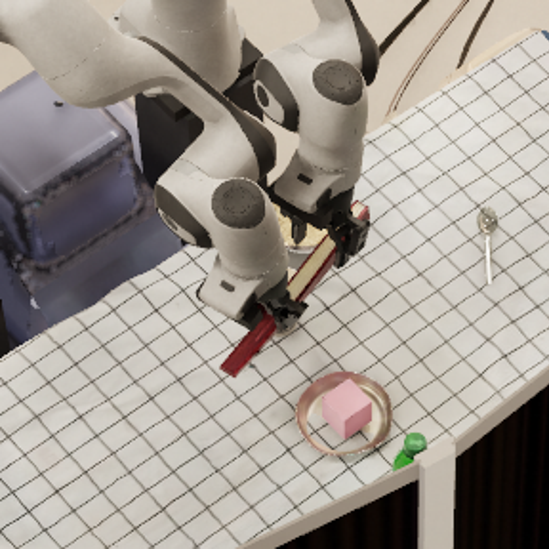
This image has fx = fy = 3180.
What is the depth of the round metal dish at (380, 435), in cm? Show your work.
Physical size ~ 13.4 cm
Opposite edges: (295, 413), (392, 413)
Size in pixels = 392 - 295 = 97 px
Depth = focal length * physical size / size in pixels = 3180 * 13.4 / 97 = 439.3 cm
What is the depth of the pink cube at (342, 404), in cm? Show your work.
Physical size ~ 7.0 cm
Opposite edges: (329, 391), (364, 425)
Size in pixels = sqrt((364 - 329)**2 + (425 - 391)**2) = 49 px
Depth = focal length * physical size / size in pixels = 3180 * 7.0 / 49 = 454.3 cm
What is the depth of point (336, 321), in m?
4.535
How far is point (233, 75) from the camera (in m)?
4.750
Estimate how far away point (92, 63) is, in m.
4.007
